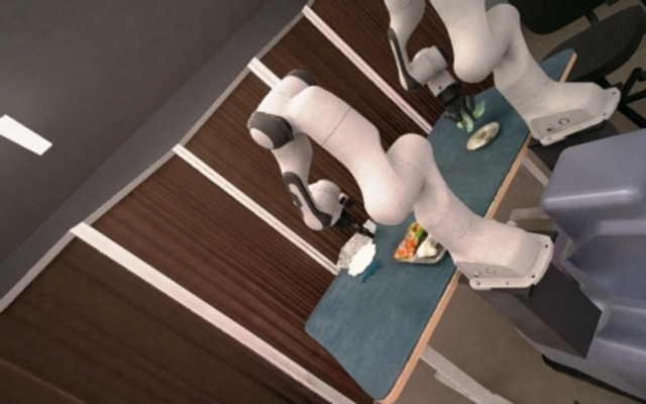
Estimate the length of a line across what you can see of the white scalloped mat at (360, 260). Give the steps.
Physical span ≈ 17.0 cm
Endpoints: (349, 274), (374, 245)
Apparent span = √((374 − 349)² + (274 − 245)²) = 38 px
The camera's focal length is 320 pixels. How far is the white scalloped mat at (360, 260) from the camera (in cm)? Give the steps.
Distance from the camera = focal length × physical span ÷ apparent span = 320 × 17.0 ÷ 38 = 143.2 cm
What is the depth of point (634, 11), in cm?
145.4
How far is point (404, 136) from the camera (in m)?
0.780
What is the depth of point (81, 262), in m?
1.263
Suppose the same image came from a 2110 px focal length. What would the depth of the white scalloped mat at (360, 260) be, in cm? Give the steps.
Distance from the camera = focal length × physical span ÷ apparent span = 2110 × 17.0 ÷ 38 = 943.9 cm
